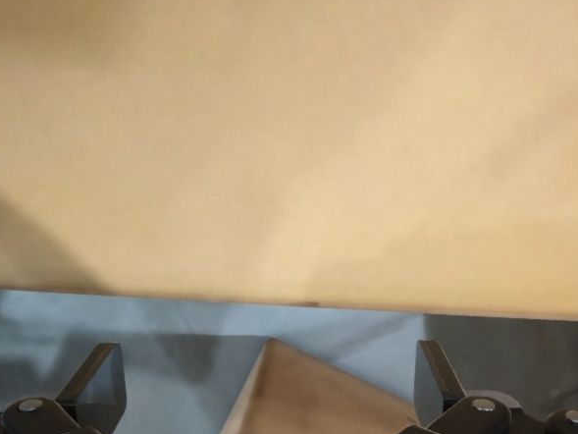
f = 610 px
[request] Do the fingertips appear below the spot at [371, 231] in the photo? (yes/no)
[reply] yes
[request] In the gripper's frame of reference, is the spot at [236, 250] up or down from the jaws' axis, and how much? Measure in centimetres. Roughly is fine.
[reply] up: 2 centimetres
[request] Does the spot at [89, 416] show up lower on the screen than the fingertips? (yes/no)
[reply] yes
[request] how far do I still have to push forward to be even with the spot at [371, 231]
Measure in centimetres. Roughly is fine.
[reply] 5 centimetres
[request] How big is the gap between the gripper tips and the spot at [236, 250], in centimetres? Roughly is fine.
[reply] 5 centimetres
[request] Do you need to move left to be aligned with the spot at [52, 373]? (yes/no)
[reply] yes
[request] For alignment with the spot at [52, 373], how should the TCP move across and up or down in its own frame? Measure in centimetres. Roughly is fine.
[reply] left: 22 centimetres; down: 17 centimetres
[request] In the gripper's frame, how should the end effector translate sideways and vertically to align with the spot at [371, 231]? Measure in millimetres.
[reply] right: 35 millimetres; up: 29 millimetres
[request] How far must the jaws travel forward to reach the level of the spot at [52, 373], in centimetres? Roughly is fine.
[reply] 33 centimetres
